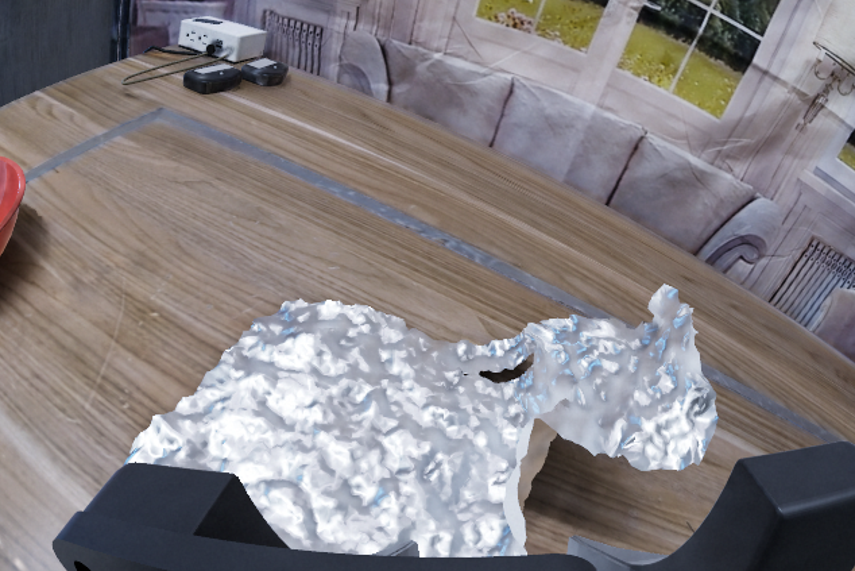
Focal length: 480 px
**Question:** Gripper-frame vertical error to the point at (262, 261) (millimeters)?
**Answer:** Move the gripper 37 mm up.

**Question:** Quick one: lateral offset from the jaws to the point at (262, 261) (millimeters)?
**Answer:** Probably 173 mm to the left.

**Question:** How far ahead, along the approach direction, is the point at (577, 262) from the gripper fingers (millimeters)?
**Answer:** 384 mm in the pointing direction.

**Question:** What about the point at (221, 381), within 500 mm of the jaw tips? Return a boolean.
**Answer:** True

